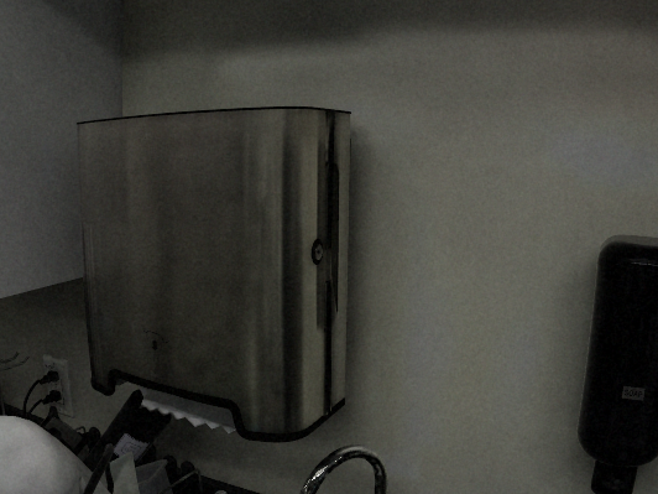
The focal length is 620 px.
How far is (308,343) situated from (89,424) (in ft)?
2.188

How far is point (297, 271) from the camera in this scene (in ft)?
2.119

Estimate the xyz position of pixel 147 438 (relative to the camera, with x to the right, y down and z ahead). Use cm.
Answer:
(-28.0, 29.4, 89.6)

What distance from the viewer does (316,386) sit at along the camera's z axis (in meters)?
0.693

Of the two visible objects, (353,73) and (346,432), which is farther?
(346,432)

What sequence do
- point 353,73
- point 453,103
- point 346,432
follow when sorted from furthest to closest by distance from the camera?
1. point 346,432
2. point 353,73
3. point 453,103

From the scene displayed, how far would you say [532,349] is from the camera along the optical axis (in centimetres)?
72.4

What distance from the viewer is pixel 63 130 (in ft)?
2.798

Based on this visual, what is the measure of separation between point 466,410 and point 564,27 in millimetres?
489

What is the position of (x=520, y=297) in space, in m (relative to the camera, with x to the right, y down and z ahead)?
(0.231, 0.060, 0.724)

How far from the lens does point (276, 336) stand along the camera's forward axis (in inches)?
25.73

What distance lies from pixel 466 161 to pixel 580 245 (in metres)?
0.169

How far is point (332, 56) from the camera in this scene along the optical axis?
0.789 m

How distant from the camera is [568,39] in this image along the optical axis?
65.6cm

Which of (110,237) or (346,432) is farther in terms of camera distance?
(346,432)

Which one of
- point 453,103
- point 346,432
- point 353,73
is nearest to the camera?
point 453,103

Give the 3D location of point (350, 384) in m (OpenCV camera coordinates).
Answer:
(0.030, 0.189, 0.842)

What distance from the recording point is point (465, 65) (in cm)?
71.5

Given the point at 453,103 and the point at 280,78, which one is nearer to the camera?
the point at 453,103

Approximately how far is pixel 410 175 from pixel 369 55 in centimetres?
16.3

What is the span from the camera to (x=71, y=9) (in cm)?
83.5

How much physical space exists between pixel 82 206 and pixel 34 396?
63.1cm

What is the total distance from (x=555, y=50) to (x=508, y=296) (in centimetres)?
29.9
